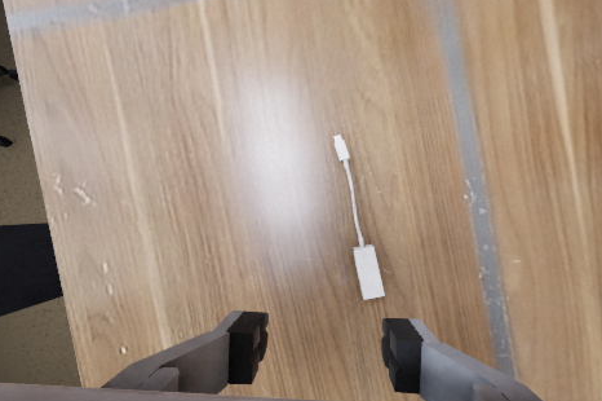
Question: Which side of the fingers is the white connector at (366, 267) on, and how far over in mm? Format: JSON Count right as positive.
Answer: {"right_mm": 39}

Question: Could you estimate how far the white connector at (366, 267) is from the camera in mm? Format: JSON
Answer: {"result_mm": 191}

Question: How far past the fingertips, in the pointing direction, is point (578, 321) in mm? Format: JSON
Answer: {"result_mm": 121}

Question: how much do we shift the wrist sideways to center the fingers on point (578, 321)
In mm, please. Format: JSON Positive means right.
Answer: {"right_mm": 260}

